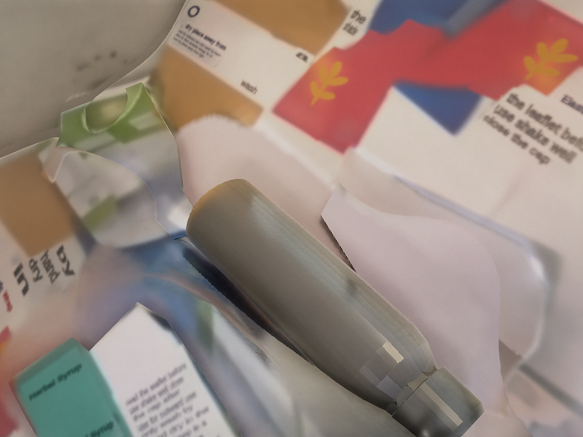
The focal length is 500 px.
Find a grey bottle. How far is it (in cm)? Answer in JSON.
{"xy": [252, 237], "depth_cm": 30.9}
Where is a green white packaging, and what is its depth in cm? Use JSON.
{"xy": [146, 144], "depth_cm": 43.7}
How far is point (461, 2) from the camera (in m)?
0.370
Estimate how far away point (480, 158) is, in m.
0.322
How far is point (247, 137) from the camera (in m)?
0.414
